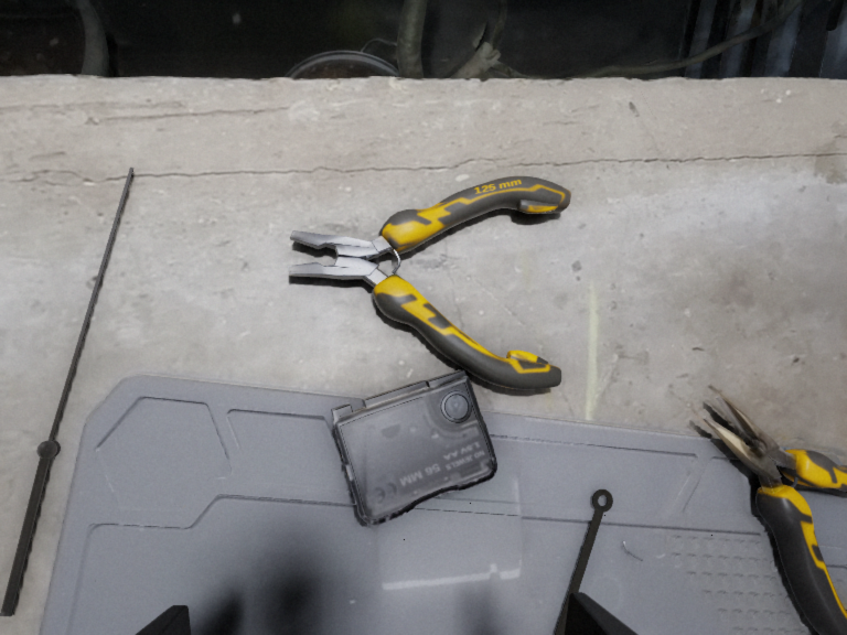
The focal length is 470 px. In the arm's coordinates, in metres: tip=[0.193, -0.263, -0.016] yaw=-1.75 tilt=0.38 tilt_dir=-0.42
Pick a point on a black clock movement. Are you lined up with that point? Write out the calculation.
Black clock movement: at (404, 470)
Where the gripper would land: (364, 513)
Offset right in the picture: about 0.016 m
Offset up in the picture: about 0.015 m
Picture right, in the arm's axes = (cos(yaw), sin(yaw)) = (cos(-1.75), sin(-1.75)) = (-0.178, -0.984)
Picture up, in the arm's axes = (-sin(yaw), cos(yaw)) = (0.984, -0.178)
Move = offset right * picture right + offset up * picture up = 0.016 * (-0.178, -0.984) + 0.015 * (0.984, -0.178) = (0.012, -0.018) m
Goal = tip + move = (0.193, -0.263) + (0.012, -0.018) = (0.205, -0.281) m
Length of the move = sqrt(0.012^2 + (-0.018)^2) = 0.022 m
Lined up (within 0.02 m)? 0.022 >= 0.02, so no
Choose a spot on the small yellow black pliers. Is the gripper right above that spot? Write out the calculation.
Small yellow black pliers: at (451, 214)
Where the gripper would land: (364, 513)
Offset right in the picture: about 0.034 m
Offset up in the picture: about 0.120 m
Picture right, in the arm's axes = (cos(yaw), sin(yaw)) = (cos(-1.75), sin(-1.75)) = (-0.178, -0.984)
Picture up, in the arm's axes = (-sin(yaw), cos(yaw)) = (0.984, -0.178)
Move = offset right * picture right + offset up * picture up = 0.034 * (-0.178, -0.984) + 0.120 * (0.984, -0.178) = (0.112, -0.055) m
Goal = tip + move = (0.193, -0.263) + (0.112, -0.055) = (0.305, -0.318) m
Length of the move = sqrt(0.112^2 + (-0.055)^2) = 0.125 m
Lined up (within 0.02 m)? 0.125 >= 0.02, so no
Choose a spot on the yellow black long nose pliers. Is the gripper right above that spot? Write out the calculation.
Yellow black long nose pliers: at (811, 583)
Where the gripper would land: (364, 513)
Offset right in the picture: about 0.198 m
Offset up in the picture: about -0.038 m
Picture right, in the arm's axes = (cos(yaw), sin(yaw)) = (cos(-1.75), sin(-1.75)) = (-0.178, -0.984)
Picture up, in the arm's axes = (-sin(yaw), cos(yaw)) = (0.984, -0.178)
Move = offset right * picture right + offset up * picture up = 0.198 * (-0.178, -0.984) + (-0.038) * (0.984, -0.178) = (-0.073, -0.188) m
Goal = tip + move = (0.193, -0.263) + (-0.073, -0.188) = (0.120, -0.451) m
Length of the move = sqrt((-0.073)^2 + (-0.188)^2) = 0.202 m
Lined up (within 0.02 m)? 0.202 >= 0.02, so no
